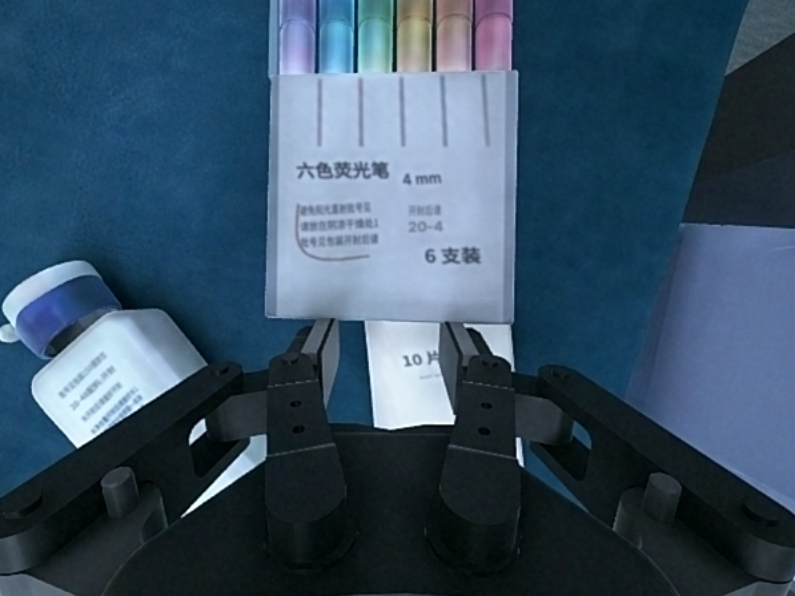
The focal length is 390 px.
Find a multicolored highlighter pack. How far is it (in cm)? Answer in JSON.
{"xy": [357, 180], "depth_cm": 14.9}
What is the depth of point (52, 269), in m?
0.197
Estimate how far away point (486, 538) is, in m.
0.055
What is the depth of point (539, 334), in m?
0.233
